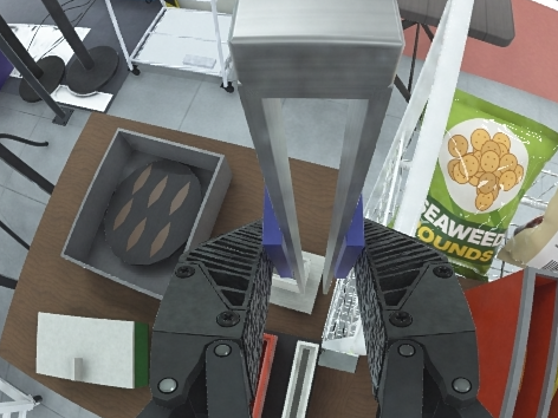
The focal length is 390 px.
[request] Looking at this photo, what's the depth of the point at (194, 118), in centimetres? Return JSON.
[reply] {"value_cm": 159.7}
[request] Has the dark grey round disc at (159, 222) got more than 20 centimetres of space between it and the camera? Return JSON.
[reply] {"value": true}
[request] Looking at this photo, what's the depth of the post at (89, 77), in centimetres? Return JSON.
[reply] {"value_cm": 168.2}
[request] How much is the distance from the post at (89, 77) to the dark grey round disc at (159, 222), in centimetres? Return JSON.
[reply] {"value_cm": 158.2}
[request] Between the point at (153, 266) and the point at (110, 138), which is at greater depth? Return JSON.
[reply] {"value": "point at (110, 138)"}
[request] Ranking the point at (508, 380) and the point at (359, 367) by distance from the camera, which comes out farther? Return JSON.
[reply] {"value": "point at (359, 367)"}
